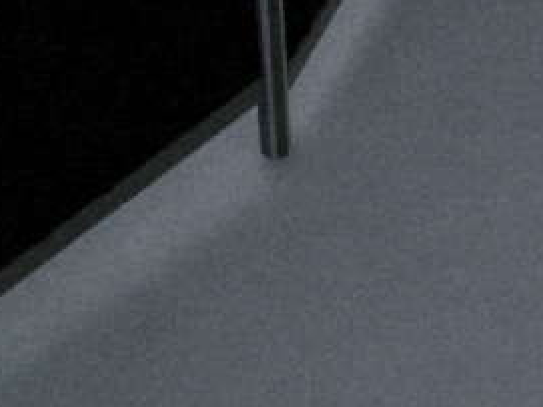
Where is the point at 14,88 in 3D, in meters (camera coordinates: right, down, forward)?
(-0.246, -0.110, 4.495)

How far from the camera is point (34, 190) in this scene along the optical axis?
15.109 ft

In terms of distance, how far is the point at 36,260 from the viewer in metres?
4.66

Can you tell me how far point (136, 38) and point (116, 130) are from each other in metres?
0.11

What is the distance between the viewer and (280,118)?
4824mm

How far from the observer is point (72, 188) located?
4.65 meters

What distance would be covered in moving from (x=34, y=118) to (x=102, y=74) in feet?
0.28

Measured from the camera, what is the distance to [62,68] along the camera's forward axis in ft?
14.87

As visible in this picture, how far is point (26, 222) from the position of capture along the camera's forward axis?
4626 mm

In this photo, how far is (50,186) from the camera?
15.165 feet

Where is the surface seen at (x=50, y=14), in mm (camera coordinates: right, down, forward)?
(-210, -180, 4473)

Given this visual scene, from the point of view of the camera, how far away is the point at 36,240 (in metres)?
4.65

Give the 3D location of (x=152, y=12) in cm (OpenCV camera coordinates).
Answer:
(-11.6, -18.6, 458.8)

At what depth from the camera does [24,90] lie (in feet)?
14.79
